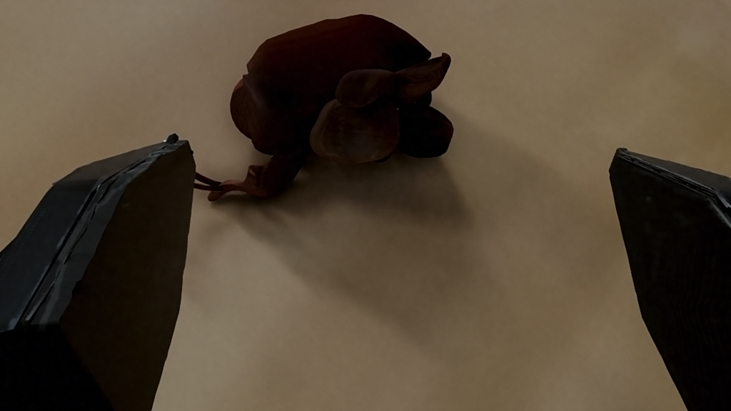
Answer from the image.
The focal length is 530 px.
Input: Distance of the spot at (240, 157) from the lens, in millimeters?
Output: 258 mm.
Input: I want to know how far the spot at (145, 158) is from the camera. I need it in millimeters.
Output: Somewhere near 86 mm.
Input: What distance separates the spot at (240, 157) from the spot at (336, 83), in millimeters?
Output: About 70 mm apart.
Input: How far into the scene is the spot at (575, 142), counting from the camera, in millimeters?
Output: Somewhere near 301 mm.
Input: Which is further off, the spot at (439, 298) or the spot at (336, 83)?
Output: That's the spot at (439, 298).
